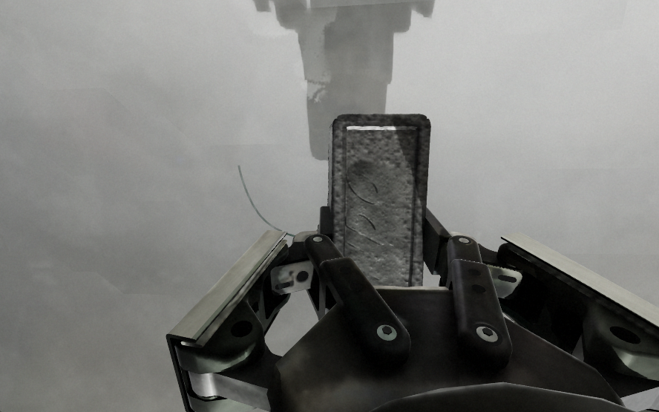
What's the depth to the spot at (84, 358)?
31.5 cm
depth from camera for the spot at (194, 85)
23.0 cm
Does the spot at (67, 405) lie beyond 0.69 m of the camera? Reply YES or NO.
NO
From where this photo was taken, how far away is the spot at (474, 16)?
21.3 cm
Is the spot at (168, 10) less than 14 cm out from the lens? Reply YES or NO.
NO
